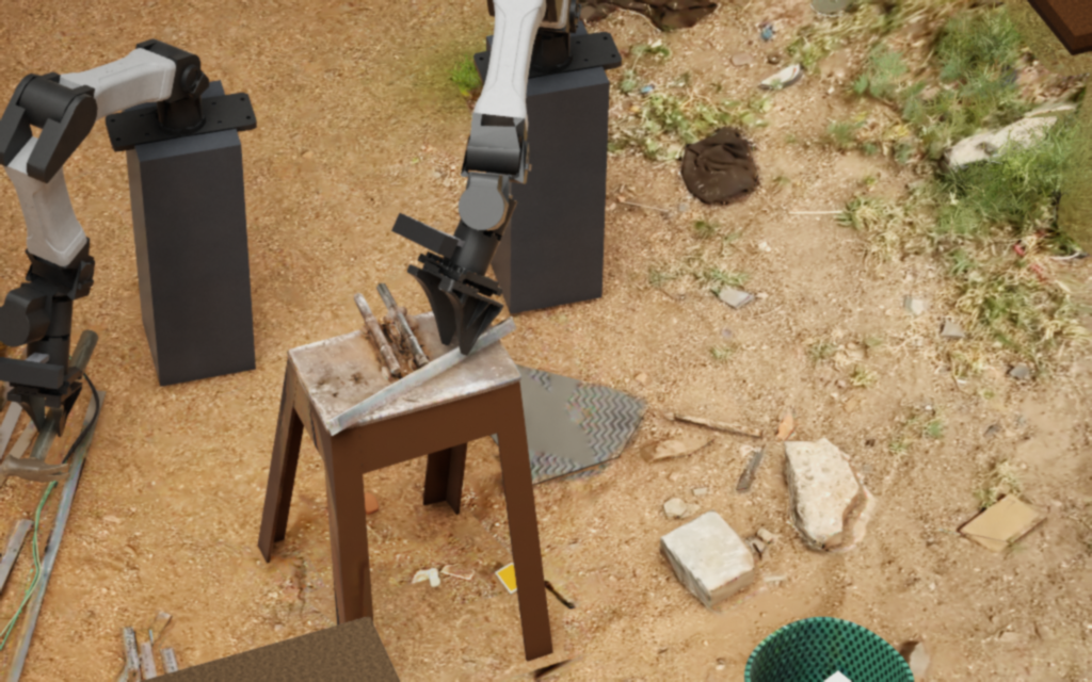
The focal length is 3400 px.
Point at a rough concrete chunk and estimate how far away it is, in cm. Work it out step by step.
Position in the image: (821, 468)
Opposite edges: (789, 494), (859, 492)
Size in pixels = √((859 - 789)² + (494 - 492)²) = 70 px
Real size ≈ 9.7 cm
Depth = focal length · real size / size in pixels = 3400 · 9.7 / 70 = 471.1 cm
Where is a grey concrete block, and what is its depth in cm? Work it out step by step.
Position in the image: (728, 558)
Opposite edges: (681, 525), (740, 589)
Size in pixels = √((740 - 681)² + (589 - 525)²) = 87 px
Real size ≈ 12.3 cm
Depth = focal length · real size / size in pixels = 3400 · 12.3 / 87 = 480.7 cm
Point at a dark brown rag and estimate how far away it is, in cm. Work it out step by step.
Position in the image: (727, 159)
Opposite edges: (685, 184), (752, 154)
Size in pixels = √((752 - 685)² + (184 - 154)²) = 73 px
Real size ≈ 11.7 cm
Depth = focal length · real size / size in pixels = 3400 · 11.7 / 73 = 544.9 cm
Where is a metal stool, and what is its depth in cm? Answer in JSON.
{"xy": [370, 368], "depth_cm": 429.7}
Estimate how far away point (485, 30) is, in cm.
542.5
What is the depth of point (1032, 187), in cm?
505.9
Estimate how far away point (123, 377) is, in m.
4.90
